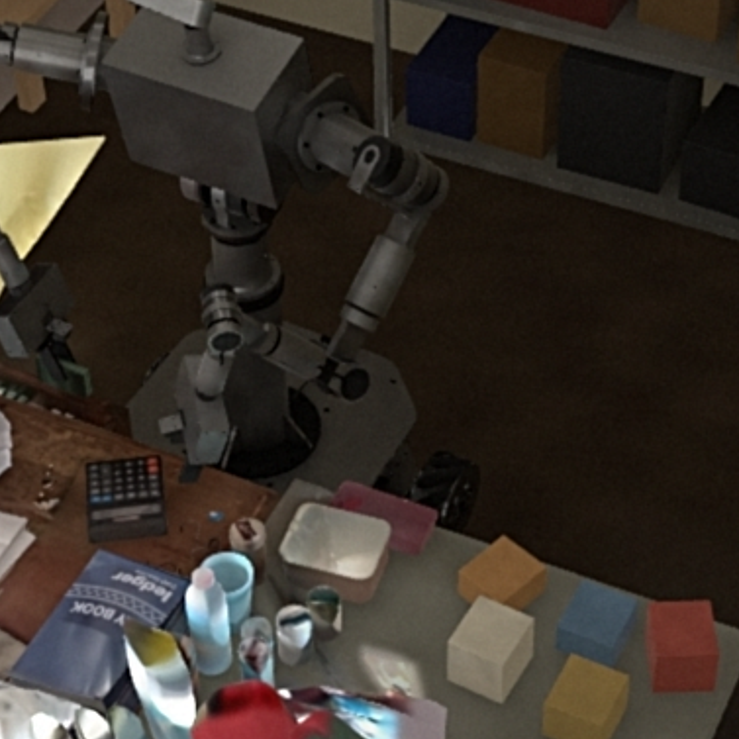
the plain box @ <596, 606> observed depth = 3.24 meters.
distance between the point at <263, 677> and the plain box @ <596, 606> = 0.50 meters.
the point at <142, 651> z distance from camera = 2.98 meters.
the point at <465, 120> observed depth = 5.06 meters.
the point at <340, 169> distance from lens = 3.40 meters.
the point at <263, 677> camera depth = 3.16 meters.
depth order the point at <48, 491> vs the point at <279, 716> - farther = The point at <48, 491>.
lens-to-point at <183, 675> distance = 2.99 meters.
